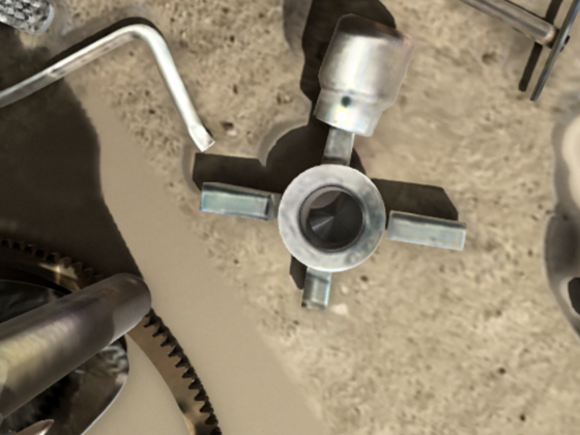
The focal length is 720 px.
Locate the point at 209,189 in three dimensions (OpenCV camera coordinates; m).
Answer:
(-0.057, -0.020, 0.509)

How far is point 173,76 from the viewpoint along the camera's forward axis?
0.53 metres

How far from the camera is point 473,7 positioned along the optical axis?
0.51m

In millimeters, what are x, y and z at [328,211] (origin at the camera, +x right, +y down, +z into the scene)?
(28, -4, 527)

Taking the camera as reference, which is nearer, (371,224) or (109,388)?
(371,224)

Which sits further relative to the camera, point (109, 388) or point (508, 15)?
point (109, 388)

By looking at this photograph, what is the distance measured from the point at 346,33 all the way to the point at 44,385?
0.28 m

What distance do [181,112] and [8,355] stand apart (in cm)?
24.8

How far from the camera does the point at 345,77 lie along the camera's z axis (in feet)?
1.55

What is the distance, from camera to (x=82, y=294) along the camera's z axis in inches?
17.81

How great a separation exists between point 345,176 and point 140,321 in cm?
18.7

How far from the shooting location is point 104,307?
453mm

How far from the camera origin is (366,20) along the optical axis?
1.532ft

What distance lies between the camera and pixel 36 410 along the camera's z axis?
539 millimetres

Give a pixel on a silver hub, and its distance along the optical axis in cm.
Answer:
(348,206), 52.5 cm

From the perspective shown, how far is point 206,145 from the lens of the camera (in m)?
0.53

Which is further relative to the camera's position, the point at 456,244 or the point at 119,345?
the point at 119,345

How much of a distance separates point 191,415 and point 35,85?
27.3cm
